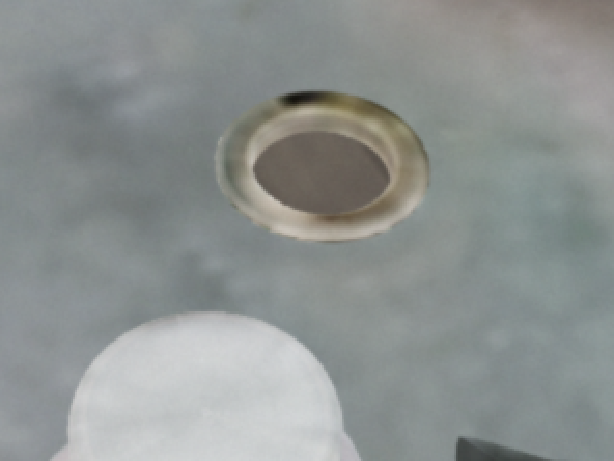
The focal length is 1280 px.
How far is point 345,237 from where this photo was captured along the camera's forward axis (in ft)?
1.423

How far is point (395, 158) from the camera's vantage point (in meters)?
0.461

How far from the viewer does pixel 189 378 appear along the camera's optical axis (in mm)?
196

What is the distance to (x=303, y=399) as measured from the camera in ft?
0.639

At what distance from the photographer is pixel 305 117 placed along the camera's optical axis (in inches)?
18.74

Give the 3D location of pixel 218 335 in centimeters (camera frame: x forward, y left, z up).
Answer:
(20.2, 1.4, -1.7)

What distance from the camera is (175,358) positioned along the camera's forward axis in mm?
199

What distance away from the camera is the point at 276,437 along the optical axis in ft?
0.623

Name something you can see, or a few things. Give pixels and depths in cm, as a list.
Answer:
- round ring [237, 142]: 46.2 cm

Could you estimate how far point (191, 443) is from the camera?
0.188 m

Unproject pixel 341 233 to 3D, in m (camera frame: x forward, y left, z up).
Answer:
(0.434, -0.011, -0.001)
